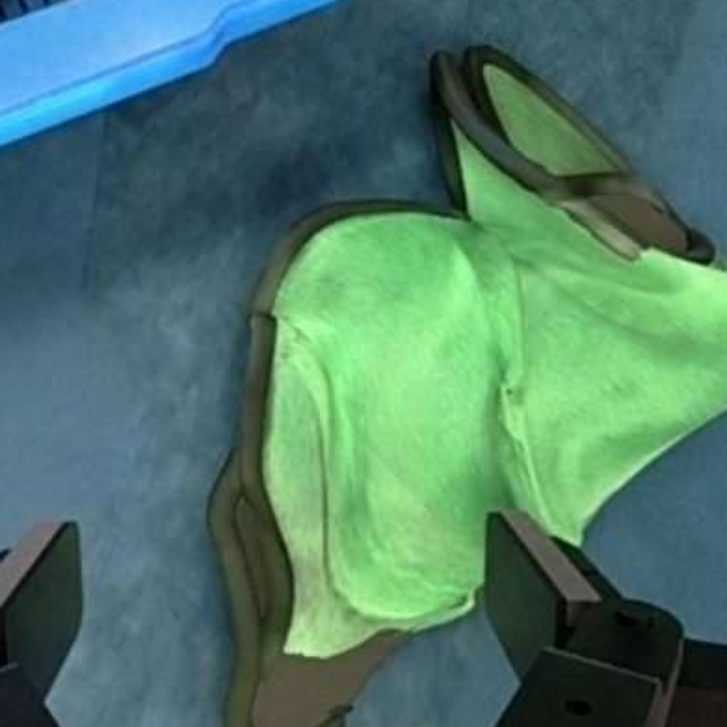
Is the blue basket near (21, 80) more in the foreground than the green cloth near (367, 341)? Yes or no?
yes
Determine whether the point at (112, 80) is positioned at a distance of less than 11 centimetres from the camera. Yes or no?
no
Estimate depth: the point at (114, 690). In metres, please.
0.251 metres or so.
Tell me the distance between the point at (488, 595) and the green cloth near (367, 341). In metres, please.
Around 0.100 metres.
